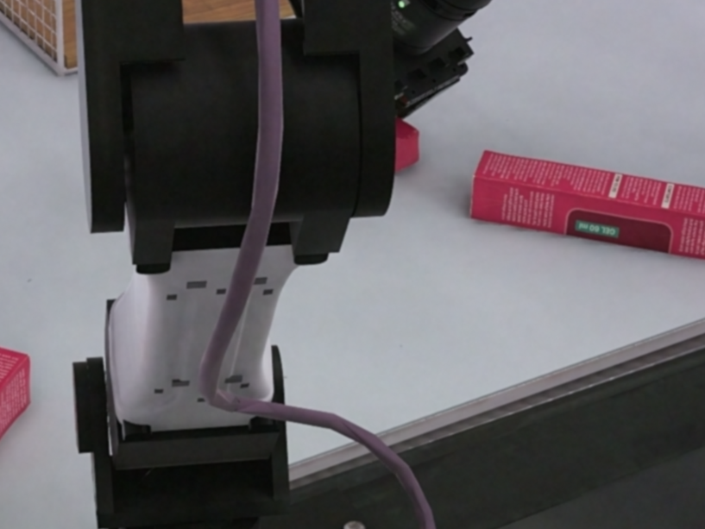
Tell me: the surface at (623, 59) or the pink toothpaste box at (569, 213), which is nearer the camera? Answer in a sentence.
The pink toothpaste box at (569, 213) is the nearer one.

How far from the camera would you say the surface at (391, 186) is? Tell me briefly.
Close to 59.1 cm.

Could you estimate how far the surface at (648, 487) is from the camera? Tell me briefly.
About 99.4 cm from the camera.

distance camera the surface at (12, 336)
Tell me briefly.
108.9 cm, roughly.

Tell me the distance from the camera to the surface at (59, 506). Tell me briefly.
97.0 cm, roughly.

